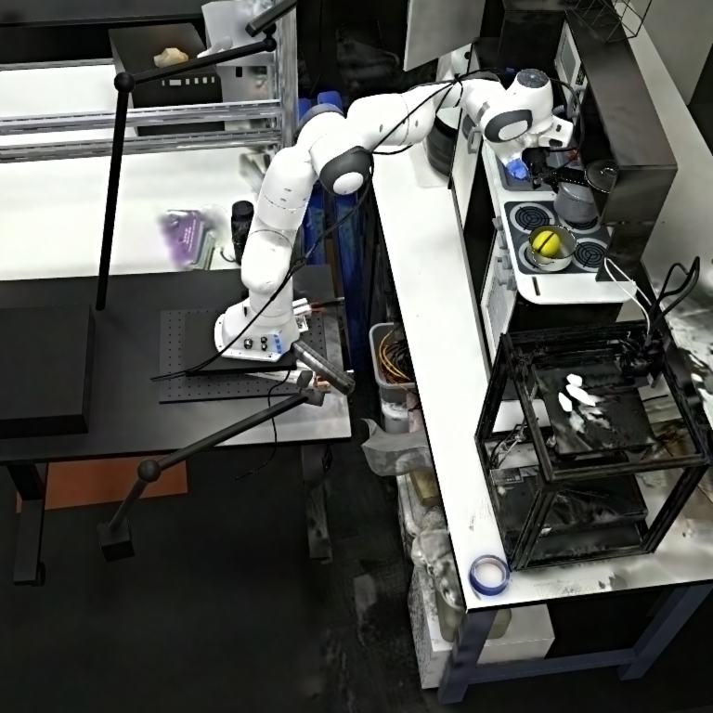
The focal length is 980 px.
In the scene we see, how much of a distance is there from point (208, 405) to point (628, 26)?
1860mm

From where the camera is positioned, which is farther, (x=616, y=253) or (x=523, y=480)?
(x=523, y=480)

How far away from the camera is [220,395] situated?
2.559m

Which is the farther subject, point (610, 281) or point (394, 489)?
point (394, 489)

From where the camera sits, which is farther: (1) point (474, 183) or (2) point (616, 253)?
(1) point (474, 183)

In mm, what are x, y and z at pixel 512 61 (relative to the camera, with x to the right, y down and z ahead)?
(416, -789, 2634)

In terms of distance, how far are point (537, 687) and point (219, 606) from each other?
109.7 cm

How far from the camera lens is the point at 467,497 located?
265.9 centimetres

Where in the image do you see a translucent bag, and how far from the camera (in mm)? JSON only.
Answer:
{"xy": [414, 448], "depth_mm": 2817}

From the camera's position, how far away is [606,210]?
225.1cm

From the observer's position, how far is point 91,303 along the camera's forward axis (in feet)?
9.014

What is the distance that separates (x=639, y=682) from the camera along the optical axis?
3265 millimetres

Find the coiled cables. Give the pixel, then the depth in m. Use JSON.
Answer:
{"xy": [399, 367], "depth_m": 3.316}

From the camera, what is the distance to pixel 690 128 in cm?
289.8

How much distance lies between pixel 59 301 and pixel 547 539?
1481mm

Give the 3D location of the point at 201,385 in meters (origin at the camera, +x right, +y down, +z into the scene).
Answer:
(-0.405, 0.077, 2.576)

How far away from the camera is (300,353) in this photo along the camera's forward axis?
2.134m

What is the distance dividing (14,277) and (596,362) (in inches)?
75.13

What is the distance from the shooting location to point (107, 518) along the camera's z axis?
353.9 cm
